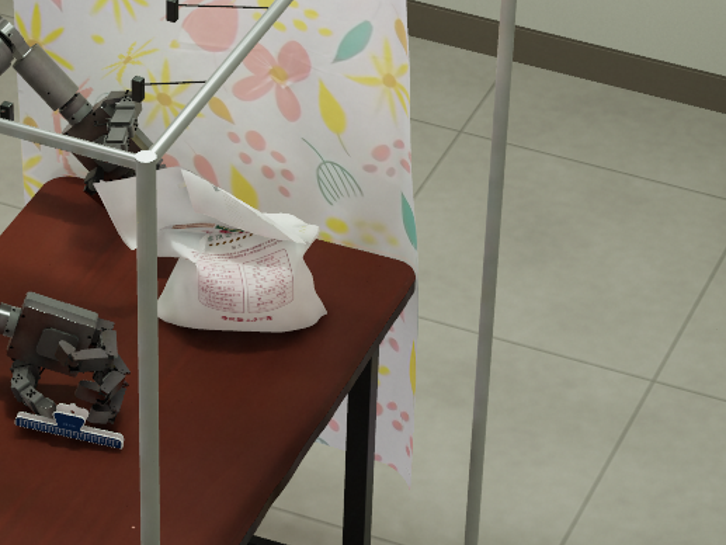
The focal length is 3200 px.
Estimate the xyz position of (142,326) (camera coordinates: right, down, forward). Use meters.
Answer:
(-0.237, 0.058, 3.442)

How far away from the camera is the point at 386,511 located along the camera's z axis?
5.398 metres

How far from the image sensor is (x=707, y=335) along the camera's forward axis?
5.826m

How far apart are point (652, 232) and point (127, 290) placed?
169.5 centimetres

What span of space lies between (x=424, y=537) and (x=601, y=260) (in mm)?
873

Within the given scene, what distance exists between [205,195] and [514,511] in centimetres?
120.0

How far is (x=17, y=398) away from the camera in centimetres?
439.1

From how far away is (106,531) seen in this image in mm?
4212

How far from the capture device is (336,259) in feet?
15.485

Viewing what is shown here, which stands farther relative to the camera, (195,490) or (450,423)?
(450,423)

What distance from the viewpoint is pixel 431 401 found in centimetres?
564.5

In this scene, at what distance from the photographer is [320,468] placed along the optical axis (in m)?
5.485

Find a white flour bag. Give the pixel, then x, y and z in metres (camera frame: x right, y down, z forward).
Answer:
[216,250], at (-0.205, -0.030, 4.504)

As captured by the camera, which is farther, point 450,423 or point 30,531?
point 450,423

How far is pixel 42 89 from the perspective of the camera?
181.82 inches

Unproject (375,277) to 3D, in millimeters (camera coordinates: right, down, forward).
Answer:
(18, 7, 4686)

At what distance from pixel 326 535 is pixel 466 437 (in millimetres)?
362
